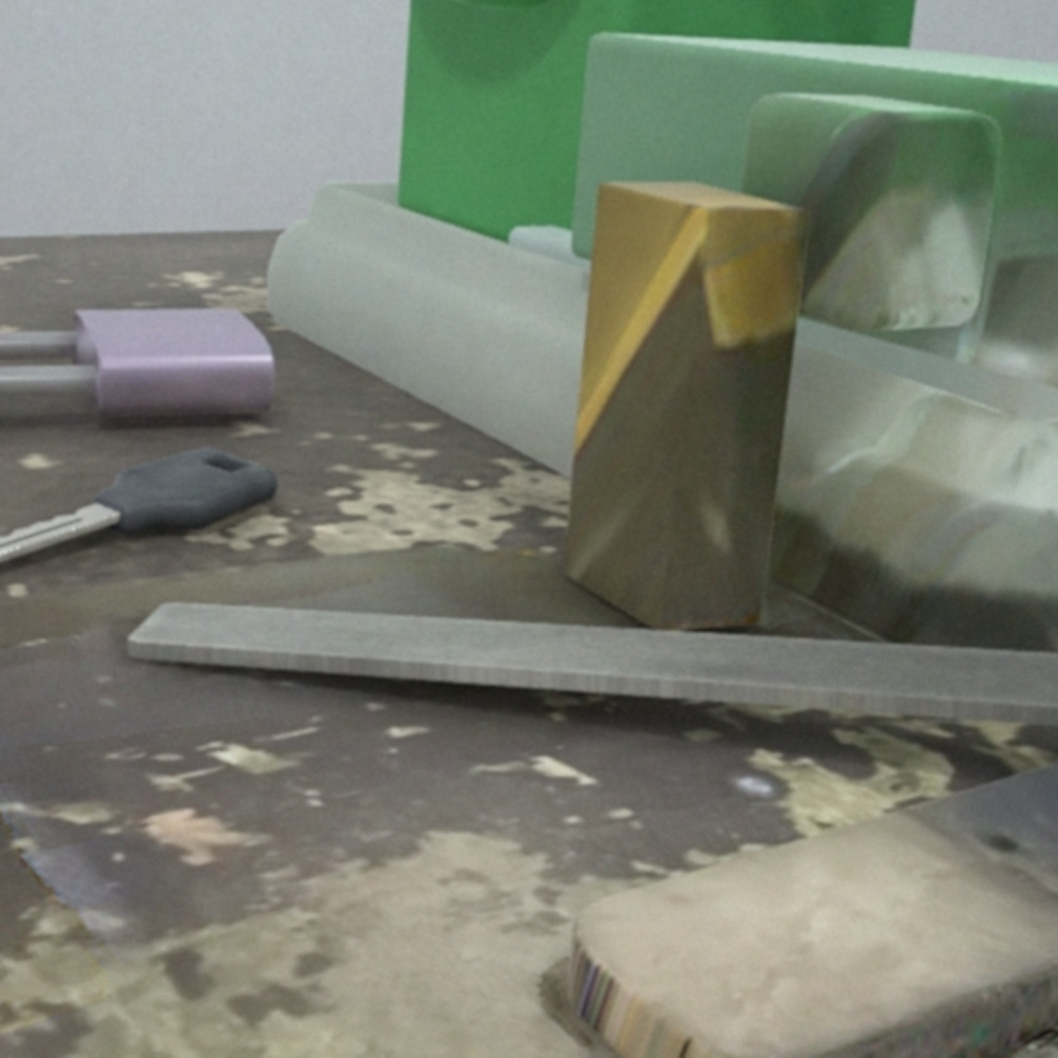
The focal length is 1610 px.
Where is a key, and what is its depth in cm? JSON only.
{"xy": [210, 483], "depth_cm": 34.1}
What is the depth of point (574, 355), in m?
0.387
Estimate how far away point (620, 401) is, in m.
0.304
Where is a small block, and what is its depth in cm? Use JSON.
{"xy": [694, 481], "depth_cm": 29.3}
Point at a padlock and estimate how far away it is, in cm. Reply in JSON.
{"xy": [153, 345], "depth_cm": 40.4}
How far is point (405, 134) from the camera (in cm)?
50.2
